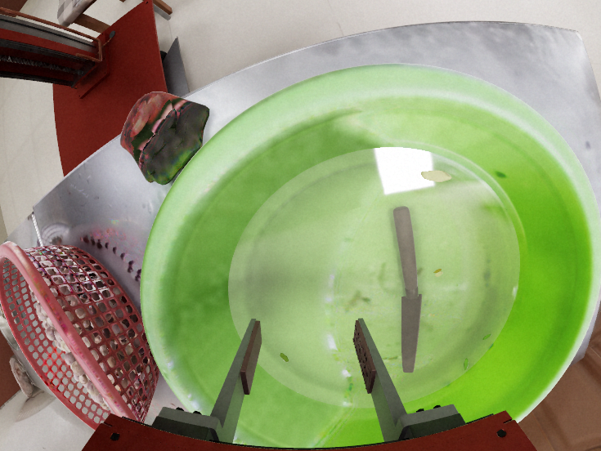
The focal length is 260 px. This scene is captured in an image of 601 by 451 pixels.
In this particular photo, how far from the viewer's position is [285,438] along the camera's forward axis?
0.225m

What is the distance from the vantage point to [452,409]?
0.251ft

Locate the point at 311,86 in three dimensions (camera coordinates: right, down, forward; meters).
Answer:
(0.005, -0.067, 0.114)

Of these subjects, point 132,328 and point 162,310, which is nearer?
point 162,310

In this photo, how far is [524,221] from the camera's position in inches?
7.12

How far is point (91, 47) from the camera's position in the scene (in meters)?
0.521

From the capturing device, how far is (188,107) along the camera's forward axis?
0.769 ft

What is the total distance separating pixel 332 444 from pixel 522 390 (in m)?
0.222

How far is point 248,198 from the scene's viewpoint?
19.3 cm

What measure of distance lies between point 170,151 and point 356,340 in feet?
0.801

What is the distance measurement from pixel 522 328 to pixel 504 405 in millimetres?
89

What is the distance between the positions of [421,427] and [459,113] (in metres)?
0.153

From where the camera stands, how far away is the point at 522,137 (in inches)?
4.25

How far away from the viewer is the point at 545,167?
0.379ft

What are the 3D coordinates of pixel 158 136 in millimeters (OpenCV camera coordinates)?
(-147, -92, 234)

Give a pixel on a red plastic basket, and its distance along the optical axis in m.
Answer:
(75,344), 0.176 m

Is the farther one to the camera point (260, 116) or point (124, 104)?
point (124, 104)

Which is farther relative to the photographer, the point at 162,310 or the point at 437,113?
the point at 162,310
